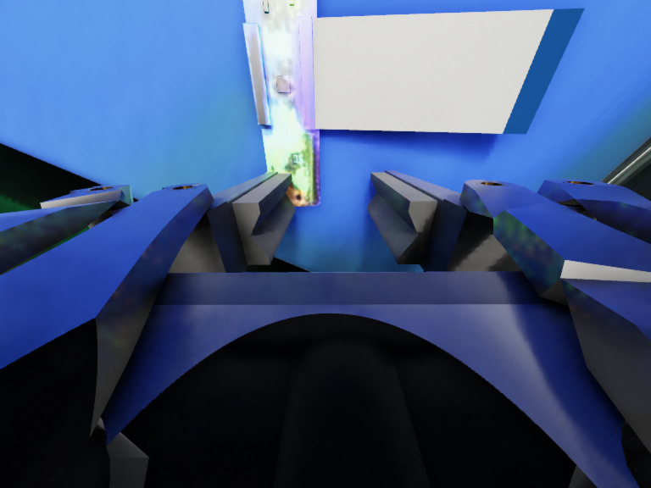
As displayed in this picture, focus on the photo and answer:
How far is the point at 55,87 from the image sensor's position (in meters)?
0.09

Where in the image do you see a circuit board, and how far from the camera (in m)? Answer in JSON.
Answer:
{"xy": [402, 56], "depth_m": 0.076}

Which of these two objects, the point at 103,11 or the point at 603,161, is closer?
the point at 103,11

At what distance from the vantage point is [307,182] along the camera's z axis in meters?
0.11

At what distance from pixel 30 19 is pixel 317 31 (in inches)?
4.59

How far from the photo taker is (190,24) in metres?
0.08

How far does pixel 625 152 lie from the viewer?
0.10m

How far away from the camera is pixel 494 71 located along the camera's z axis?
7.5cm

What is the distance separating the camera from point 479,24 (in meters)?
0.07

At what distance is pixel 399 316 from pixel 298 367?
0.036ft

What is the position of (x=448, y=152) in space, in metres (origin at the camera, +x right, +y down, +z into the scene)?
(0.067, -0.049, 0.102)

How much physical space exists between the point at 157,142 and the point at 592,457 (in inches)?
5.81

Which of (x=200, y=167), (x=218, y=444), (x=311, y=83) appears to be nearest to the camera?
(x=218, y=444)

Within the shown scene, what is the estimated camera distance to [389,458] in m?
0.01

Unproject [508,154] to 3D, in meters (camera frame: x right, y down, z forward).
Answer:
(0.099, -0.049, 0.103)

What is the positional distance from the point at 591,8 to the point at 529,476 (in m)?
0.16

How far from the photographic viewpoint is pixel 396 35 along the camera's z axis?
74 millimetres

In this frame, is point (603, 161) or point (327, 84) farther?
point (603, 161)
